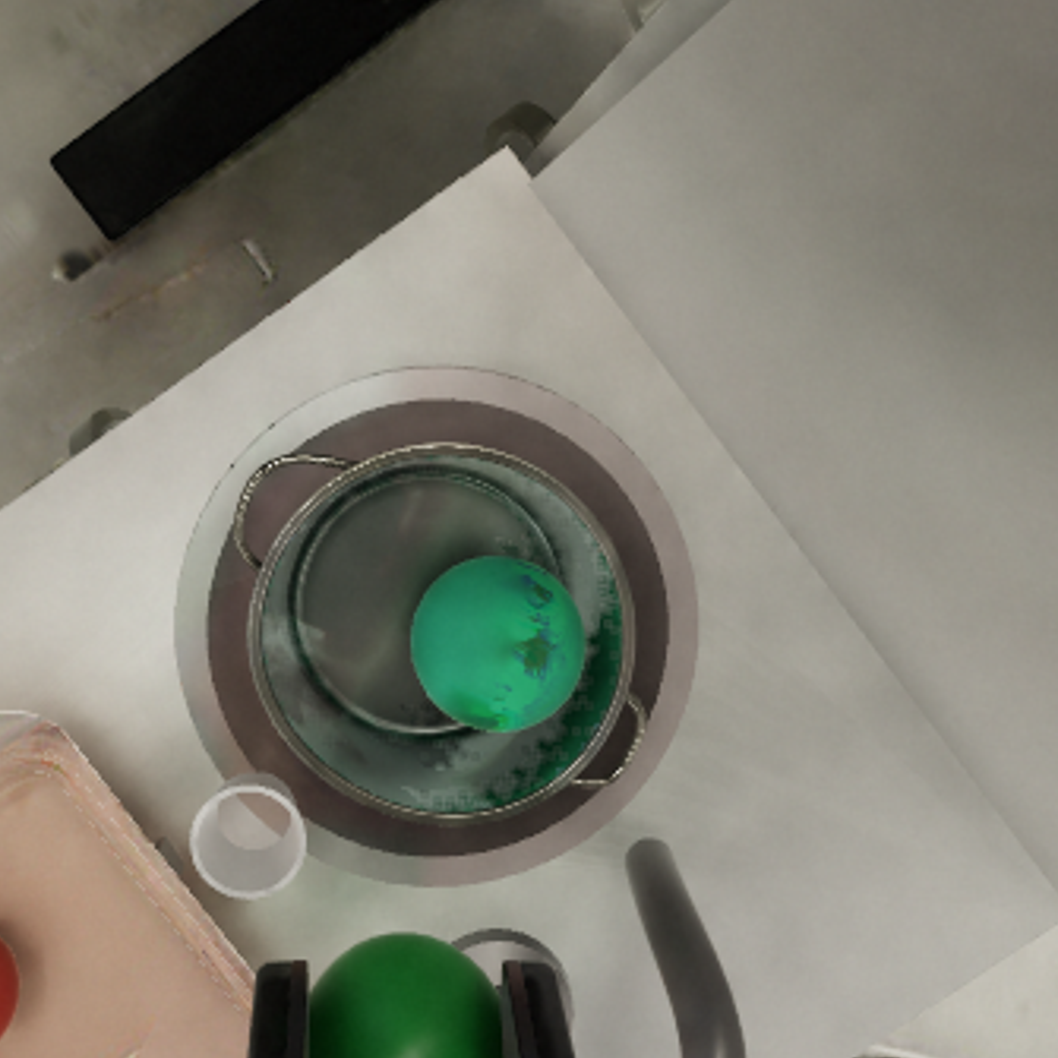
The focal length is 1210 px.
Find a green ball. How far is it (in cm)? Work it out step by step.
Position in the image: (475, 652)
Edge pixels: (498, 555), (498, 731)
Size in pixels = 731 − 555 = 176 px
Actual size ≈ 5.6 cm
Depth = focal length × actual size / size in pixels = 1210 × 5.6 / 176 = 38.5 cm
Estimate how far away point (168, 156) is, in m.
0.826
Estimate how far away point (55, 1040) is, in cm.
38.0
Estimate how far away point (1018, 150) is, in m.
0.155
